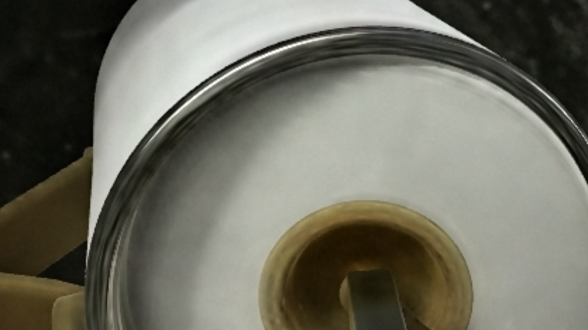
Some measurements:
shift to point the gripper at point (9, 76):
Left by 11.2 centimetres and up by 1.5 centimetres.
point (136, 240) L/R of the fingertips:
Left.
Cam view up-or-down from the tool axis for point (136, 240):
Up.
